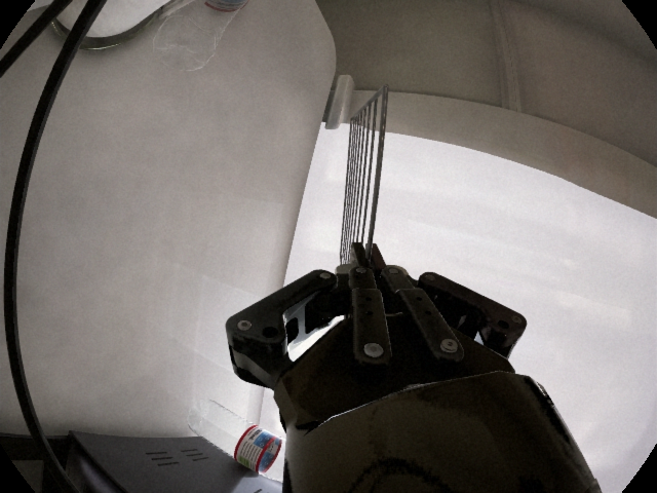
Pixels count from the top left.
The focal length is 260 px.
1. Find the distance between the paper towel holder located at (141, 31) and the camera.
5 inches.
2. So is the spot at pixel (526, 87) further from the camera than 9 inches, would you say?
yes
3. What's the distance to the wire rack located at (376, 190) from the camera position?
It's about 5 inches away.
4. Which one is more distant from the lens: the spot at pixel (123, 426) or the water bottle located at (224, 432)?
The water bottle located at (224, 432), it's more distant.
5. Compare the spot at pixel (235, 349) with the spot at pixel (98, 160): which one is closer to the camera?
The spot at pixel (235, 349) is nearer the lens.
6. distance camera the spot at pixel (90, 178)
It's 6 inches away.
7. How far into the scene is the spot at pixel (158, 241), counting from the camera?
Depth: 9 inches.
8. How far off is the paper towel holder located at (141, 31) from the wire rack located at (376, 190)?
approx 10 inches
